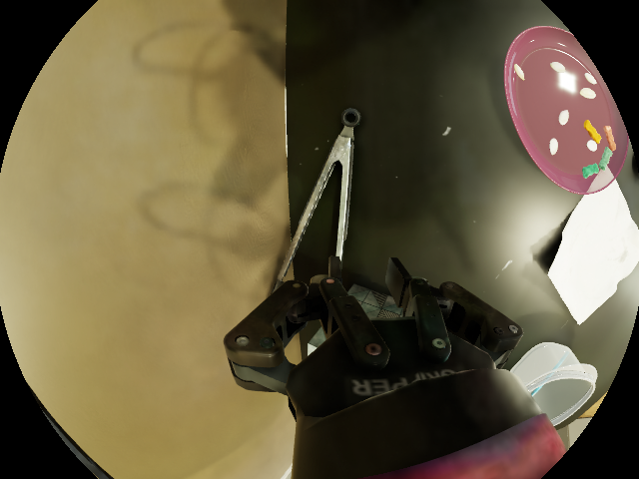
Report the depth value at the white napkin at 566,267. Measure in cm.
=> Around 15.0 centimetres.
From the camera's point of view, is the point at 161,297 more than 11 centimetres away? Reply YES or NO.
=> YES.
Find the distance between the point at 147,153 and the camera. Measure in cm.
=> Its depth is about 14.2 centimetres.
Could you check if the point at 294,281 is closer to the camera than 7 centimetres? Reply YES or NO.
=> NO.
